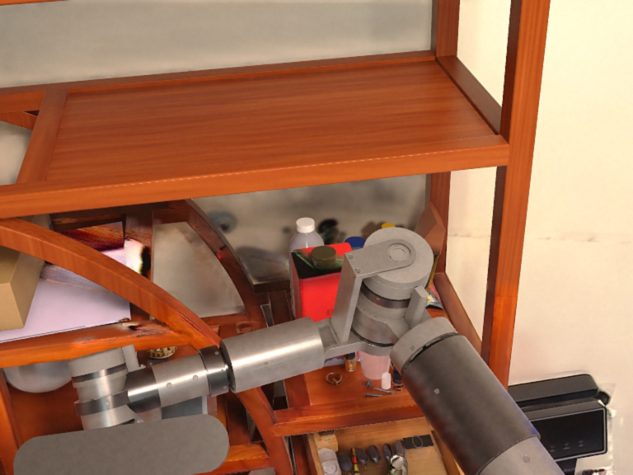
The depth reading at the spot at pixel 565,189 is 1.5 meters.
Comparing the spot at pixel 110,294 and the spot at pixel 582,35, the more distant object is the spot at pixel 582,35.
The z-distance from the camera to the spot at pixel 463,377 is 0.8 meters.
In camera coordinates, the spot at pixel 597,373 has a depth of 1.7 meters.
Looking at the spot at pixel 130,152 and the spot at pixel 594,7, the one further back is the spot at pixel 594,7.
